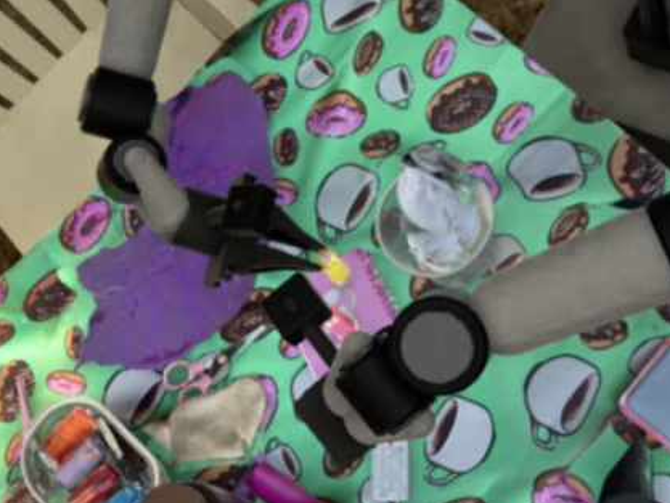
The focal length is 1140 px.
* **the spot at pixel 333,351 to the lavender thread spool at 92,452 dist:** 0.390 m
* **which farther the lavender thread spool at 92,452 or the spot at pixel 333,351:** the lavender thread spool at 92,452
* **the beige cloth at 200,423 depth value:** 1.163 m
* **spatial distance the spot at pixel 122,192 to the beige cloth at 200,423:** 0.275 m
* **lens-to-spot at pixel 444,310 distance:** 0.718 m
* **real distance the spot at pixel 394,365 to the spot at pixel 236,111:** 0.597 m
